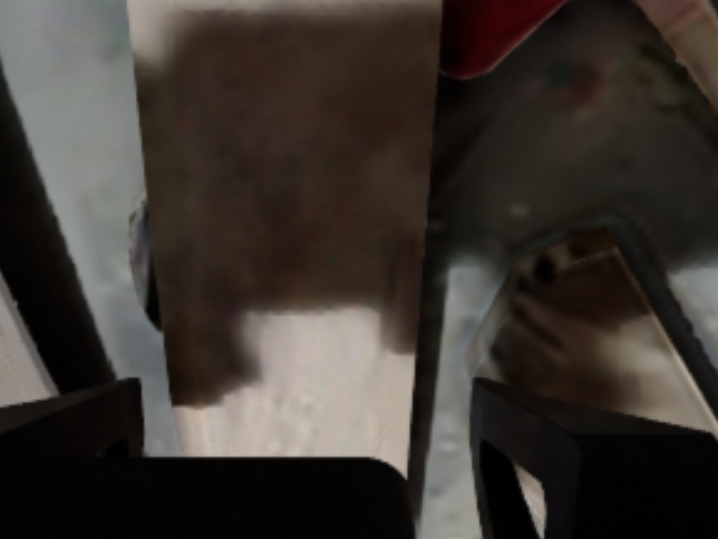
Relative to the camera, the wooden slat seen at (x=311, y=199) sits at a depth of 171 mm.
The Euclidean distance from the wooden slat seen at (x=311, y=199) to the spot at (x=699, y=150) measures 84 mm.
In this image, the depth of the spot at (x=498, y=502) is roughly 183 mm.
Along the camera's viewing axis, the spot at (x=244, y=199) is 170 mm out.
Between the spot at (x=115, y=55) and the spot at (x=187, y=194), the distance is 32 mm.
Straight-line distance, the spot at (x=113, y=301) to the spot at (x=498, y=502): 89 mm.
